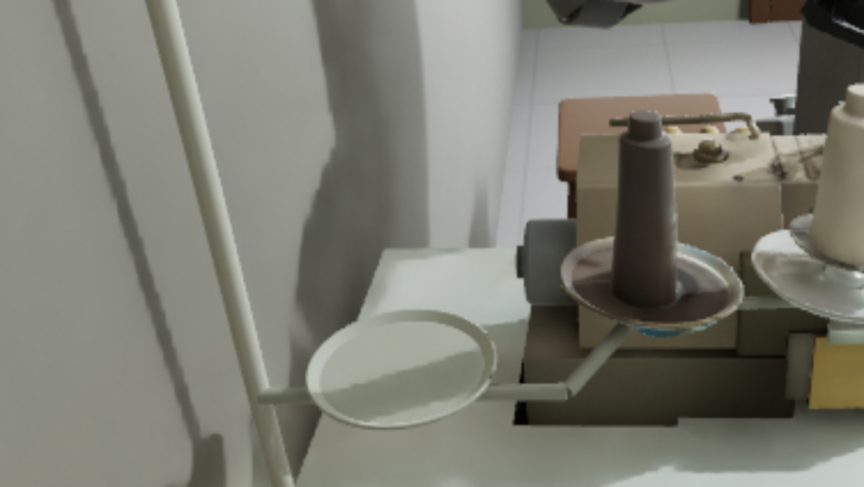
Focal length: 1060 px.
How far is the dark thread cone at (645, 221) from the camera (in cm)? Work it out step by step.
Real size ~ 12.1 cm
Edges: (645, 110), (645, 307)
Size in pixels = 307 - 110 = 197 px
Distance = focal length * real size / size in pixels = 1060 * 12.1 / 197 = 65.1 cm
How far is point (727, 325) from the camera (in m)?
0.84
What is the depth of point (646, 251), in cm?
62.9
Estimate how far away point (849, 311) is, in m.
0.66
